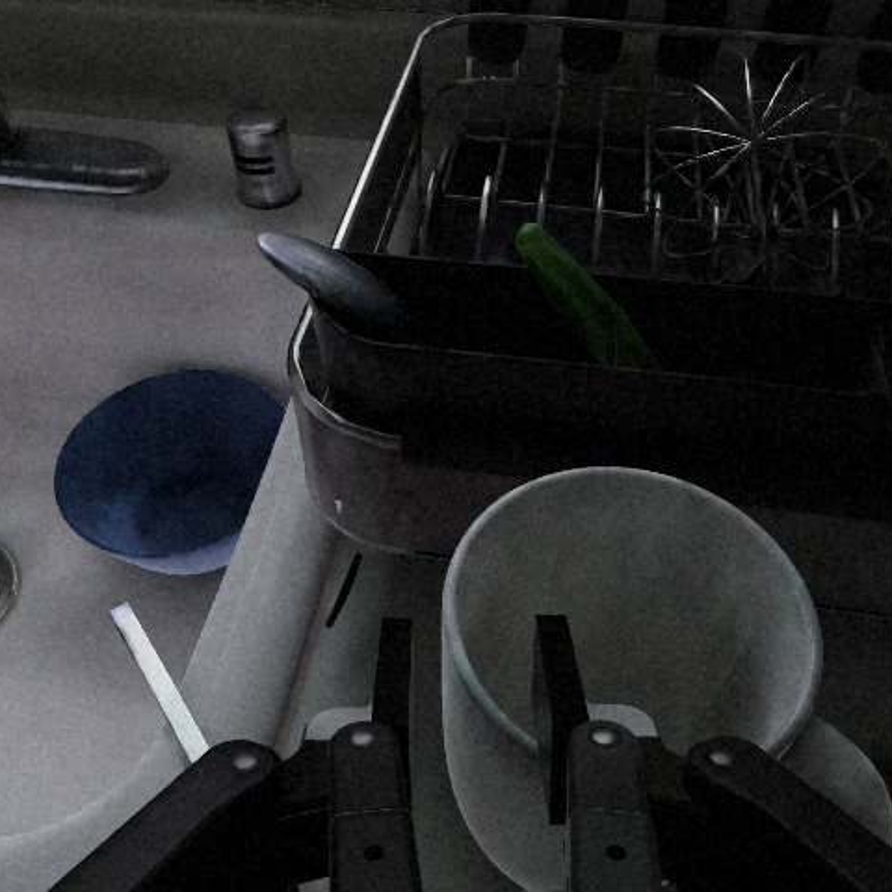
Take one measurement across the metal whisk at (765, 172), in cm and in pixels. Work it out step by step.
Physical size ≈ 6.6 cm
Endpoints: (696, 121), (843, 230)
Apparent size = √((843 − 696)² + (230 − 121)²) = 183 px
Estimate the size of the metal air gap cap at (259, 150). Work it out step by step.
Physical size ≈ 6.6 cm
Endpoints: (250, 106), (273, 209)
Apparent size = √((273 − 250)² + (209 − 106)²) = 106 px
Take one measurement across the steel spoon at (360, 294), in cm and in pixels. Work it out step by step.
Physical size ≈ 6.7 cm
Endpoints: (259, 234), (430, 336)
Apparent size = √((430 − 259)² + (336 − 234)²) = 199 px
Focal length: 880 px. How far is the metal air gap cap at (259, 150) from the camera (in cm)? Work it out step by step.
Distance from the camera = focal length × physical size / apparent size = 880 × 6.6 / 106 = 54.8 cm
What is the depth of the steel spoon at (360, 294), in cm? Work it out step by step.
Distance from the camera = focal length × physical size / apparent size = 880 × 6.7 / 199 = 29.6 cm
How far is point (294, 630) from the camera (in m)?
0.379
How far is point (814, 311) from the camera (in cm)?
29.8
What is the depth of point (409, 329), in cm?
30.7
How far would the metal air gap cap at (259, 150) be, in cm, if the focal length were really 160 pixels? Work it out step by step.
Distance from the camera = focal length × physical size / apparent size = 160 × 6.6 / 106 = 10.0 cm
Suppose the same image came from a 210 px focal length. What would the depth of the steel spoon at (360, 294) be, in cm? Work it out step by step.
Distance from the camera = focal length × physical size / apparent size = 210 × 6.7 / 199 = 7.1 cm
